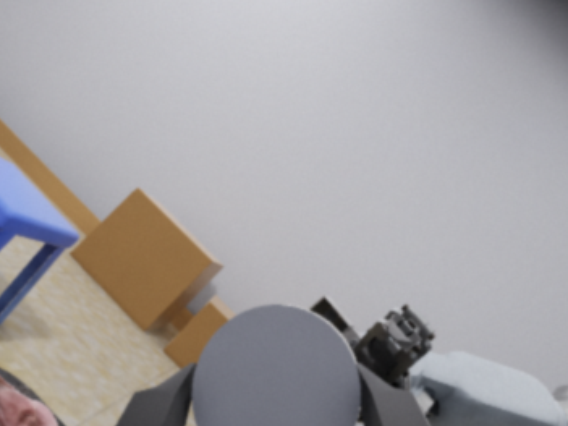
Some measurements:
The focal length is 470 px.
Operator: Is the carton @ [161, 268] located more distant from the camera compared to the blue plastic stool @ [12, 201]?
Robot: yes
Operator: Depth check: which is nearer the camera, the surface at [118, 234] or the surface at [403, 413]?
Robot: Out of the surface at [118, 234] and the surface at [403, 413], closest to the camera is the surface at [403, 413].
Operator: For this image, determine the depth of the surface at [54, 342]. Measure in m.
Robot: From the viewpoint of this photo, the surface at [54, 342] is 1.198 meters away.
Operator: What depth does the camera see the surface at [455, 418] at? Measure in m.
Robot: The scene depth at the surface at [455, 418] is 0.519 meters.
